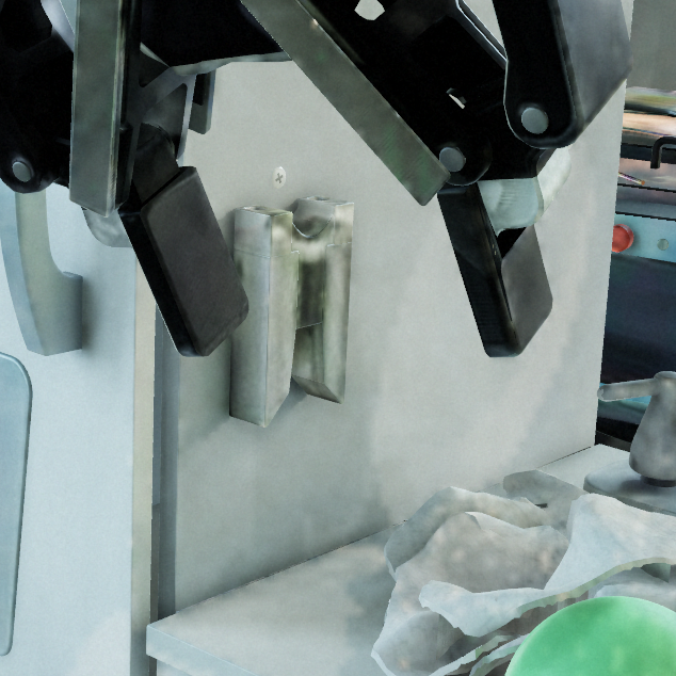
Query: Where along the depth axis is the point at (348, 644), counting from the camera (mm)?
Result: approximately 564 millimeters
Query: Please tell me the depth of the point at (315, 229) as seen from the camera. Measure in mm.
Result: approximately 576 millimeters
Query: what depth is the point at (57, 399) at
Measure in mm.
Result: approximately 581 millimeters
